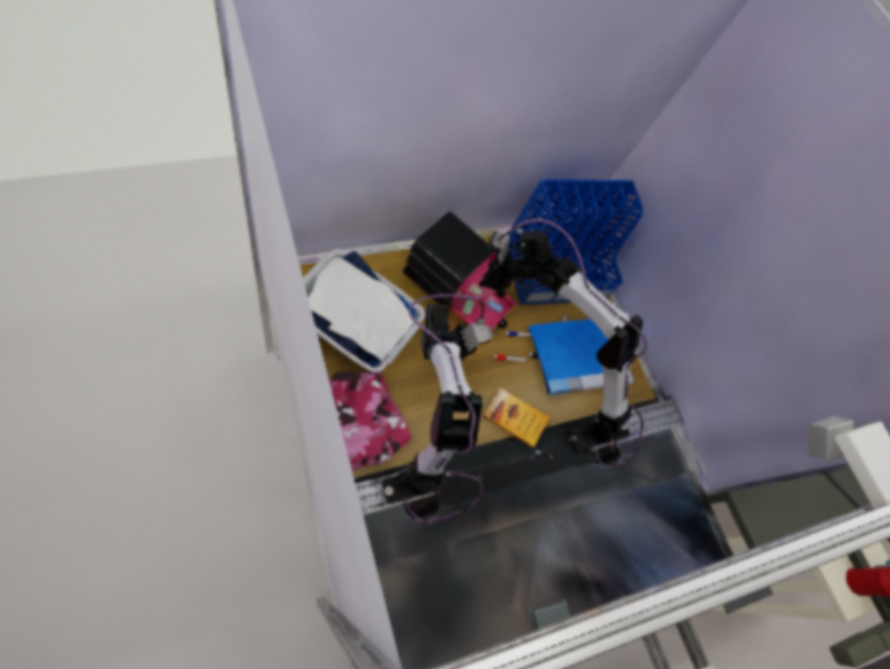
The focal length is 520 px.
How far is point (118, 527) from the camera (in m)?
1.993
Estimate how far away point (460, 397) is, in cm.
111.6
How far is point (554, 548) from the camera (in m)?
1.489
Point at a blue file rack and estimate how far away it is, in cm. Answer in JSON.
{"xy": [560, 187], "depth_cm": 155.5}
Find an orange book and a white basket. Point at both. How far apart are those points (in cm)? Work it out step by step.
Orange book: at (529, 420), depth ≈ 158.5 cm
White basket: at (411, 331), depth ≈ 152.4 cm
Gap in the image plane ≈ 44.9 cm
Depth gap = 158.5 - 152.4 = 6.1 cm
Total distance = √(gap in the image plane² + depth gap²) = √(44.9² + 6.1²) = 45.3 cm
